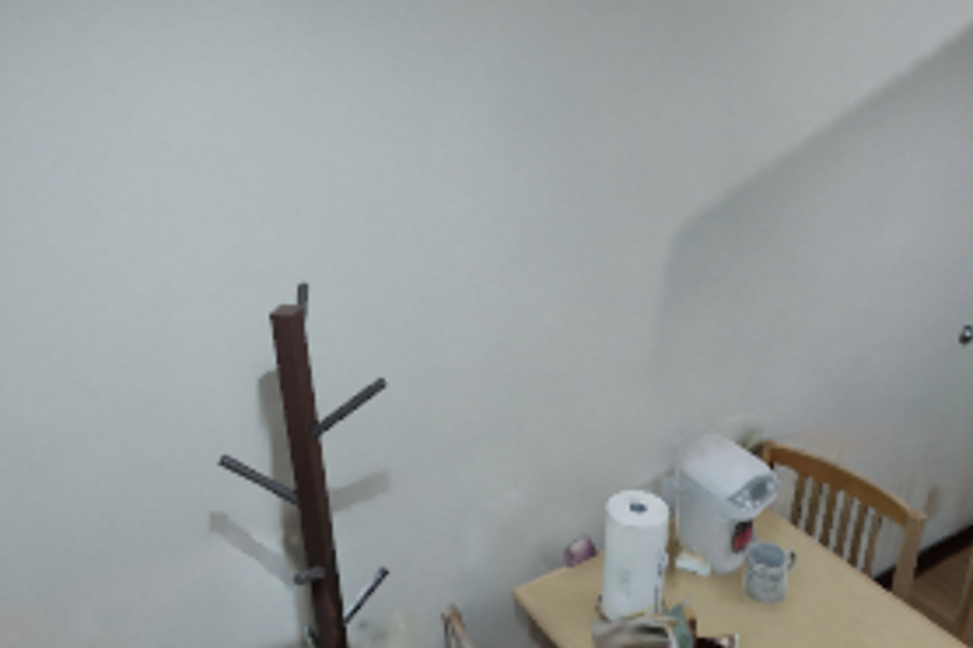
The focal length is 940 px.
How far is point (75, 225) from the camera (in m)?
1.610
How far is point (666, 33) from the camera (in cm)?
210.2
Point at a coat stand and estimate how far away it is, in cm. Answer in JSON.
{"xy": [292, 373], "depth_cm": 154.9}
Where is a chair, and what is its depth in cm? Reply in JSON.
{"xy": [911, 541], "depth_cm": 234.8}
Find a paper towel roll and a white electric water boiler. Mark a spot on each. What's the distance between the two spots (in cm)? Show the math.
Paper towel roll: pixel (631, 597), depth ≈ 213.9 cm
White electric water boiler: pixel (726, 509), depth ≈ 225.4 cm
Difference in the image plane ≈ 30.0 cm
Depth difference = 225.4 - 213.9 = 11.5 cm
Distance = sqrt(difference in the image plane^2 + depth difference^2) = sqrt(30.0^2 + 11.5^2) = 32.1 cm
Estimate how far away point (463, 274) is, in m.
2.027
